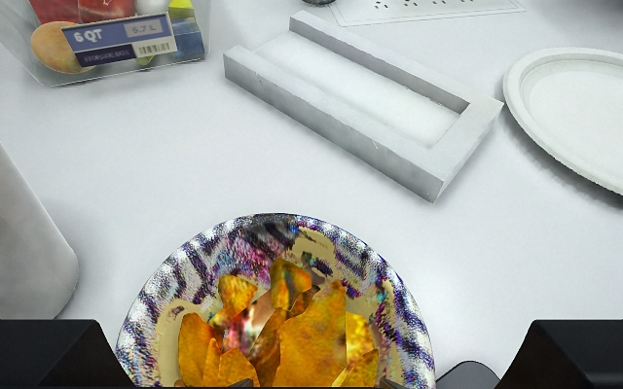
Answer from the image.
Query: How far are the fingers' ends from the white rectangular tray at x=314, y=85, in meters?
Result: Approx. 0.261 meters
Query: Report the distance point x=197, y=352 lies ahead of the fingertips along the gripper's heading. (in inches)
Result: Approx. 1.5 inches
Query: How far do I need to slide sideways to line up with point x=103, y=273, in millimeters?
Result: 131 millimeters to the left
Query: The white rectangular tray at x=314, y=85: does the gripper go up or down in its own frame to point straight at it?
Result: Up
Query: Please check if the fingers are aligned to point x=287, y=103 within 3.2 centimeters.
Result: No
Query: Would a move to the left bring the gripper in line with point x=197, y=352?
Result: Yes
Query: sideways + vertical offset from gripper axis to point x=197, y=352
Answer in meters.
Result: 0.061 meters to the left / 0.022 meters down
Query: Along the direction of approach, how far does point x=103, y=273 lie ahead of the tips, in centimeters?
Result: Approx. 8.6 centimeters
